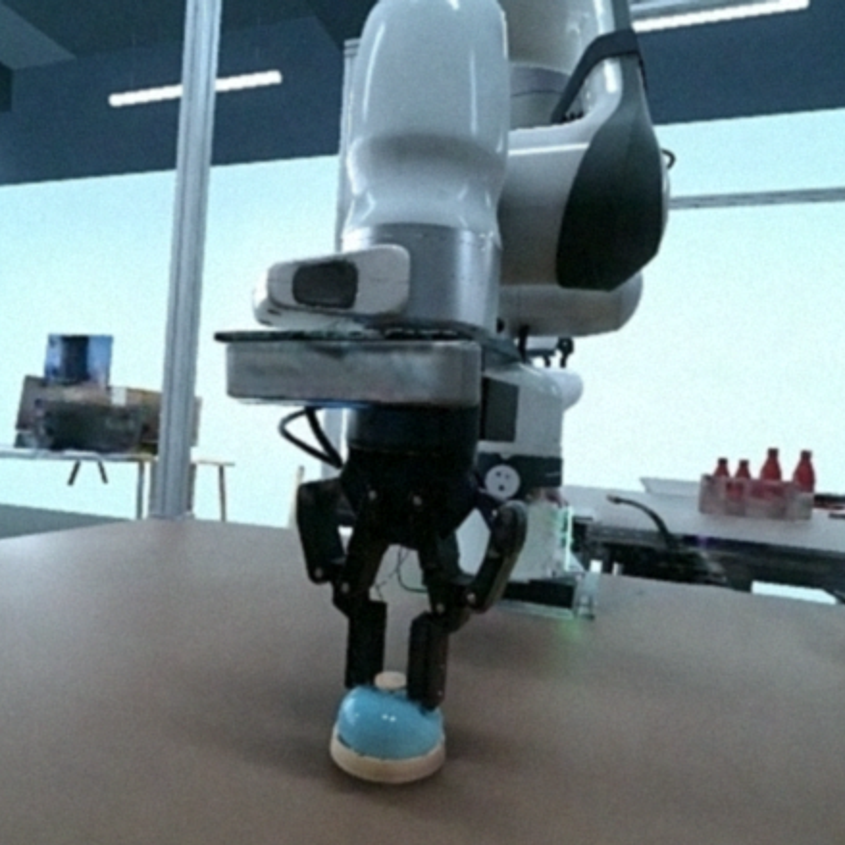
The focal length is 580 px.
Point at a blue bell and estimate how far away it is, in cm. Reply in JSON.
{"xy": [370, 716], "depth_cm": 31.3}
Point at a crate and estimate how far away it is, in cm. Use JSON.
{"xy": [747, 493], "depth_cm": 174.5}
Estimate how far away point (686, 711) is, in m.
0.417
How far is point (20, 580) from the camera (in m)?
0.612
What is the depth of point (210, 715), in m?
0.363
